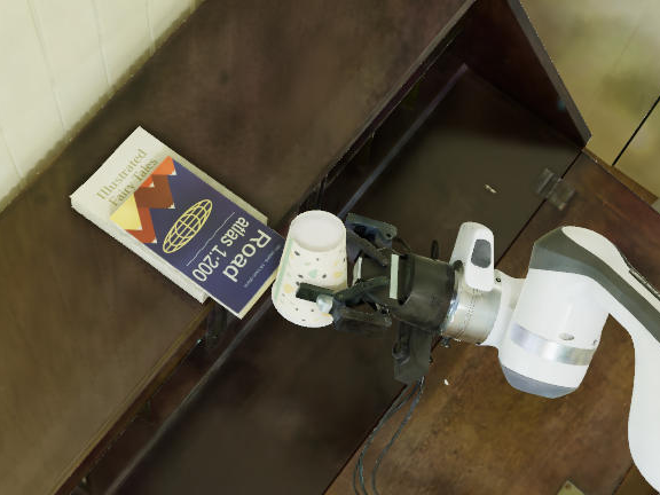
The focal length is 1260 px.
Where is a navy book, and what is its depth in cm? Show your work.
Location: (175, 201)
Endpoints: (139, 186), (270, 284)
Size in pixels = √((270 - 139)² + (284 - 186)²) = 164 px
Actual size ≈ 19.6 cm
Distance from the camera = focal length × actual size / size in pixels = 1260 × 19.6 / 164 = 150.6 cm
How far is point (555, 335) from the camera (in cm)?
131.2
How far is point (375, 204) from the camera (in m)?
1.86
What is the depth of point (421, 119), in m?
1.91
